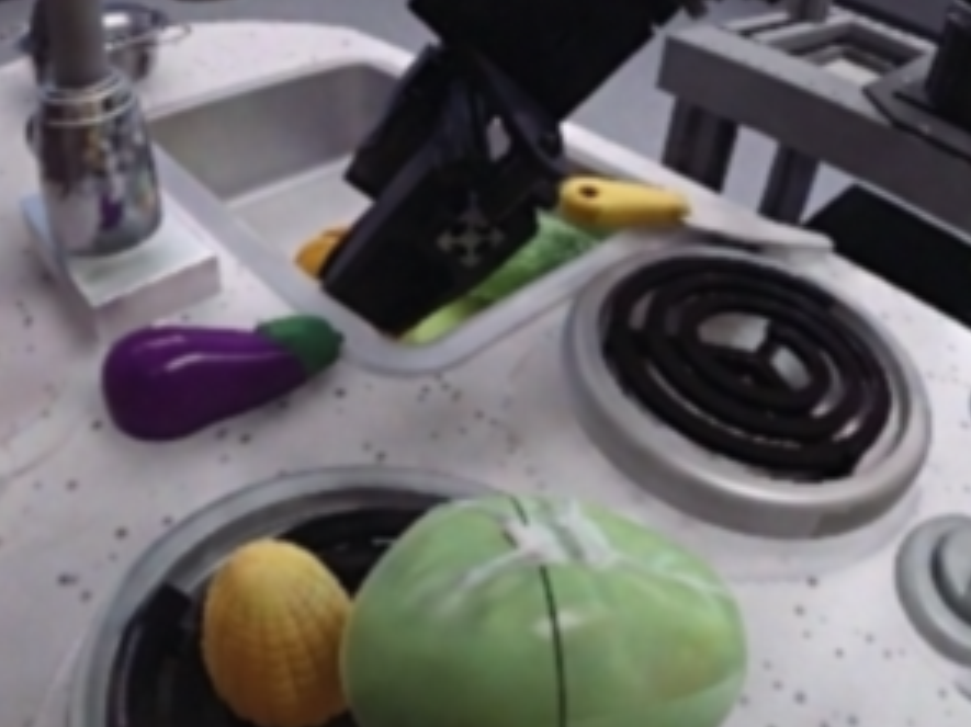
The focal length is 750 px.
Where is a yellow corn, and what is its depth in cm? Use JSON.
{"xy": [261, 597], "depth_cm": 11.3}
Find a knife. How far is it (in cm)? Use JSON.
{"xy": [584, 208], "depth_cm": 30.7}
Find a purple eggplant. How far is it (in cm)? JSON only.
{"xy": [202, 366], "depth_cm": 20.4}
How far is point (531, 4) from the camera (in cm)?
15.7
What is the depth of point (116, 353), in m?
0.20
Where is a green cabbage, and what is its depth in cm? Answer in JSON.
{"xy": [475, 705], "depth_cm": 9.0}
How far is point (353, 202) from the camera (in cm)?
44.2
